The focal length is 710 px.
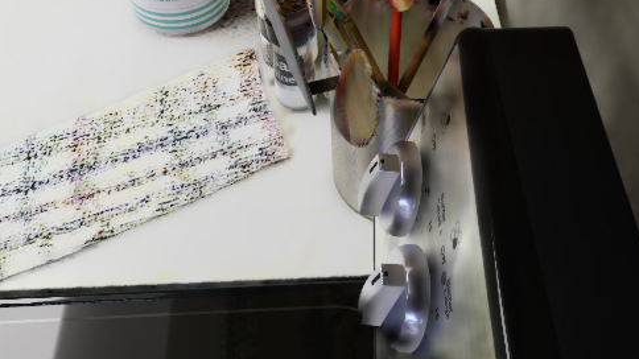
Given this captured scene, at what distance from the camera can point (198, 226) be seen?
2.026 ft

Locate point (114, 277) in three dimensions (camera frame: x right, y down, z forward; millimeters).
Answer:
(-167, 80, 591)

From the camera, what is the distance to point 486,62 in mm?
333

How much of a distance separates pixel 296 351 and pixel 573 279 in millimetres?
318

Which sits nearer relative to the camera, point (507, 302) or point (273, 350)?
point (507, 302)

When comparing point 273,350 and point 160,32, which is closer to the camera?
point 273,350

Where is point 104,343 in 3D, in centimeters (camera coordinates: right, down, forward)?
(-16.5, 12.7, 55.9)

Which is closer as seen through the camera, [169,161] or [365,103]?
[365,103]

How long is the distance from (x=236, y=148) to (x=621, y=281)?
0.448m

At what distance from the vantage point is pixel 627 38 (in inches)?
14.70

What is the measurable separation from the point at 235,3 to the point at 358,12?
268 mm

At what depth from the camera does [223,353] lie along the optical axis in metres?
0.549

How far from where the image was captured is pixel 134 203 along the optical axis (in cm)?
63.1

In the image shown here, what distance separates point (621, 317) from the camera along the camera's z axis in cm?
25.5

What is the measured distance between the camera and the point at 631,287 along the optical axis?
0.262m

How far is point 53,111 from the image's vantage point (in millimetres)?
704

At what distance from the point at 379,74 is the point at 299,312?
19.7 cm

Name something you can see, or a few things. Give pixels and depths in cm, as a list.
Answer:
- white checkered cloth (126, 155): 66.4 cm
- wooden spoon (357, 103): 40.6 cm
